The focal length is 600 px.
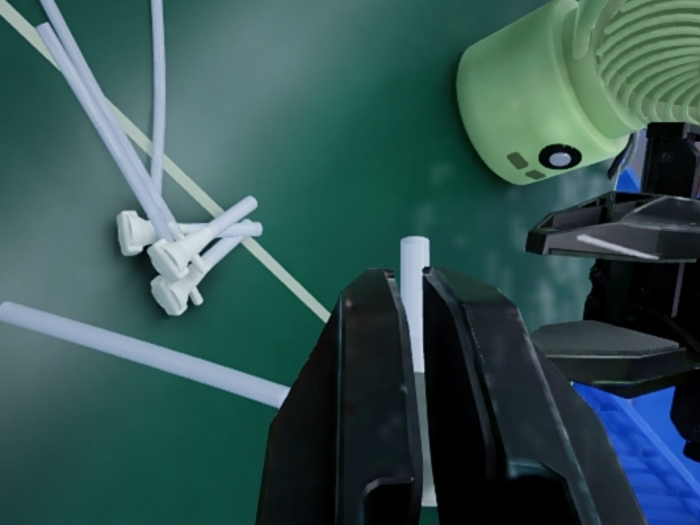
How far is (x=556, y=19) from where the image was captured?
297 millimetres

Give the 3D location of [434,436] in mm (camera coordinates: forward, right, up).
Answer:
(88, 12, -25)

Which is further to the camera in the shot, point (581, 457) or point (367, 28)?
point (367, 28)

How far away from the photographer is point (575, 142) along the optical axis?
0.30 meters

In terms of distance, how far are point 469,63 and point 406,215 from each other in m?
0.10

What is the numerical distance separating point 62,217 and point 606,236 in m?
0.15

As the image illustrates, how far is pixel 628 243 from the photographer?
0.462ft

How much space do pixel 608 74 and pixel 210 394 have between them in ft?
0.75

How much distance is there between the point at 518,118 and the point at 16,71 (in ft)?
0.74

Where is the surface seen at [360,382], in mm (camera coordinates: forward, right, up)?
(65, 1, -13)

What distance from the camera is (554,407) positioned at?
2.42 inches

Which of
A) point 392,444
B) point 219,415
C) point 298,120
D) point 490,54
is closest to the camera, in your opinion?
point 392,444

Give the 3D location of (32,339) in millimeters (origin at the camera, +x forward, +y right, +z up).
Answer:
(167, -88, -21)

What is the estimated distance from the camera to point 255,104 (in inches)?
9.37

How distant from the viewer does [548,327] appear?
0.17m

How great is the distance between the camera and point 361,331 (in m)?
0.07

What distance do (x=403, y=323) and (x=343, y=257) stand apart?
179 millimetres

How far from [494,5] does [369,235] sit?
0.21m

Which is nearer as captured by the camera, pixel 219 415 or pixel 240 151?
pixel 219 415

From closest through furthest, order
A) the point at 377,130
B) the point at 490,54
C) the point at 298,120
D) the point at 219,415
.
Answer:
the point at 219,415, the point at 298,120, the point at 377,130, the point at 490,54

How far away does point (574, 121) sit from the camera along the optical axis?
11.59 inches

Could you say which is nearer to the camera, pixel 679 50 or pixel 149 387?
pixel 149 387

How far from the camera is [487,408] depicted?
0.202 ft
